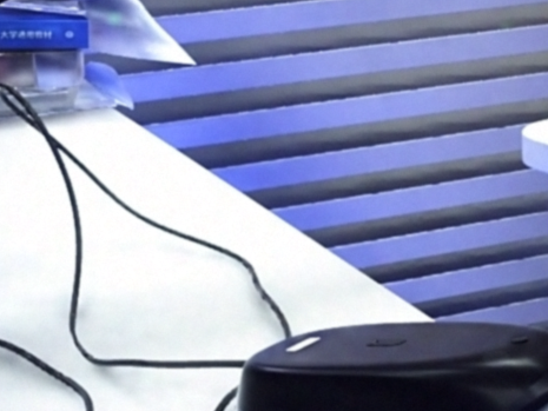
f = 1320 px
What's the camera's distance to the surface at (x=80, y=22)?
About 87.9 cm.
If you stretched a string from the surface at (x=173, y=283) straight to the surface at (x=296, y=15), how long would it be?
About 72.7 cm.
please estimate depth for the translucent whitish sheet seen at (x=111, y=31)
About 91.7 cm.
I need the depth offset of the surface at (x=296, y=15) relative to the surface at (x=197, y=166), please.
About 50.0 cm.
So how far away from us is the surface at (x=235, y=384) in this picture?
About 44.3 cm.
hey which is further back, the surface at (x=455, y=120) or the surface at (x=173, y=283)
The surface at (x=455, y=120).
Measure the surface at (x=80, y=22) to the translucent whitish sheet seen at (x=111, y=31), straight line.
About 4.1 cm.
